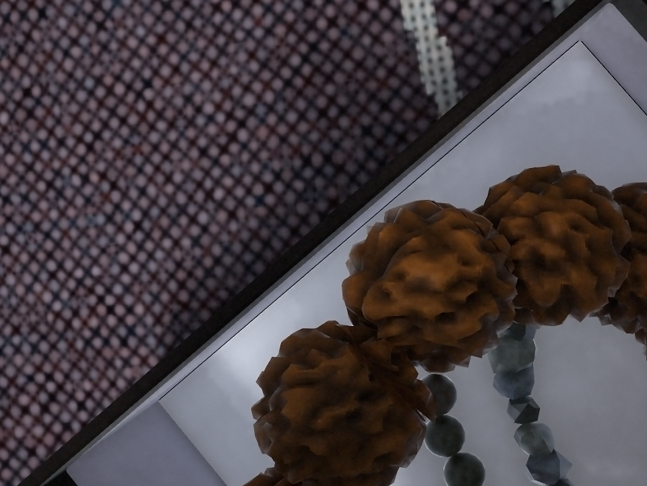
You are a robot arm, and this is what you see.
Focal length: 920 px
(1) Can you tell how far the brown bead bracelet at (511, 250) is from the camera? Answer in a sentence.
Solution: The depth of the brown bead bracelet at (511, 250) is 11.1 cm.
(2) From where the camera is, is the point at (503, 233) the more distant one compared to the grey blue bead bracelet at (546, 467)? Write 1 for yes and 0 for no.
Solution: 0
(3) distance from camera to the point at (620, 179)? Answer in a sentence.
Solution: From the lens, the point at (620, 179) is about 17.0 cm away.
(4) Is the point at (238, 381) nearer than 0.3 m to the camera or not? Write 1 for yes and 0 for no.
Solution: 1
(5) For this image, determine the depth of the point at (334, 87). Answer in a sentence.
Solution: In camera coordinates, the point at (334, 87) has a depth of 18.3 cm.
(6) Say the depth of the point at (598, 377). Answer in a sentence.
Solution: From the lens, the point at (598, 377) is about 17.4 cm away.
